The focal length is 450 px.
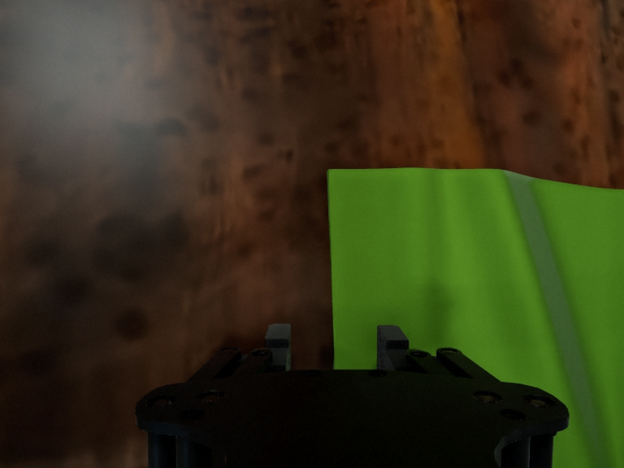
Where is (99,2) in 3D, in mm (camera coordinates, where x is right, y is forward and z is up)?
(-91, 192, 99)

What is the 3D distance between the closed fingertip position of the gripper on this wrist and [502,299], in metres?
0.090

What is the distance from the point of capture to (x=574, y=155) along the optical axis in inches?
9.55

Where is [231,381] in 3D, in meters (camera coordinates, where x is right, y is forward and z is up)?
(-0.019, 0.106, -0.035)

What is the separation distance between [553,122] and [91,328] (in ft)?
0.809

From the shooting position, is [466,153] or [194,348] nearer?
[194,348]

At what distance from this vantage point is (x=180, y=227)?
0.591 ft

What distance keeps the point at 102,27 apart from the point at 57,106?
4.1 centimetres

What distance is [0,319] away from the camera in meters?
0.157

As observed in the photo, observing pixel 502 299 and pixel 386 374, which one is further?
pixel 502 299

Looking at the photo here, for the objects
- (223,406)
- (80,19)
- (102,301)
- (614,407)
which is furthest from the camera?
(614,407)

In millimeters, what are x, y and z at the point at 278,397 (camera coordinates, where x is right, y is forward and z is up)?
(-7, 97, -36)

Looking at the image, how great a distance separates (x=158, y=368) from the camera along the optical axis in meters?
0.167

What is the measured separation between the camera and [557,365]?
0.202m

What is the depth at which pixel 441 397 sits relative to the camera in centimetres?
9.7

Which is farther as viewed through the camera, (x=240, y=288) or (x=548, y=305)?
(x=548, y=305)

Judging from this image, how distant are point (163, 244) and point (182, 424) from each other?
0.103 meters

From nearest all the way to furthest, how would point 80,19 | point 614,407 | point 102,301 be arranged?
point 102,301 → point 80,19 → point 614,407

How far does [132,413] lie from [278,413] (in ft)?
0.315

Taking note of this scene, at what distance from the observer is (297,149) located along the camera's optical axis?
0.201 m

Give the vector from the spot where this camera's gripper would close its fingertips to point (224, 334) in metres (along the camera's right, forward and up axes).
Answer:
(-0.042, 0.012, 0.003)

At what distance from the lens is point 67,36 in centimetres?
18.6

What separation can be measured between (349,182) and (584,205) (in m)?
0.129

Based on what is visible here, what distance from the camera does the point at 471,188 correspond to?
0.214 m

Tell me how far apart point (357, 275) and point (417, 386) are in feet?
0.296

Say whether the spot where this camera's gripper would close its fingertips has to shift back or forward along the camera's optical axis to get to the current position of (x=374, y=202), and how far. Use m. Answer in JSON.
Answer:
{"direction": "forward", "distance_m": 0.038}

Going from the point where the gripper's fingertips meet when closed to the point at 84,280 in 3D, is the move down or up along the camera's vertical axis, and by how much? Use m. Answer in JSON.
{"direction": "up", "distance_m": 0.025}
